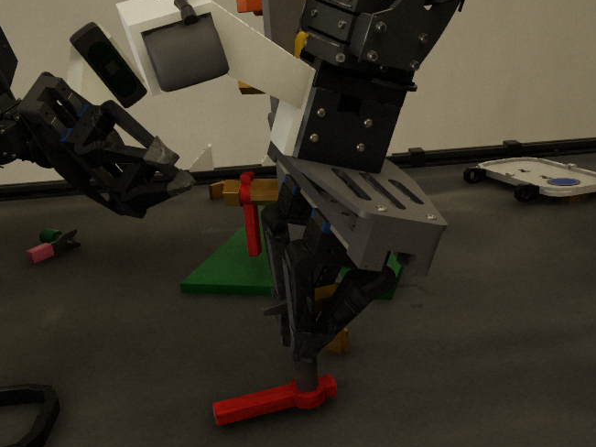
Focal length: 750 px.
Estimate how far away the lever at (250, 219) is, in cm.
62.5
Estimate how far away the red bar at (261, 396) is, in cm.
41.7
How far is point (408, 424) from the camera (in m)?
0.40
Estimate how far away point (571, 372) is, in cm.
44.3
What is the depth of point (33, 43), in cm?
192.0
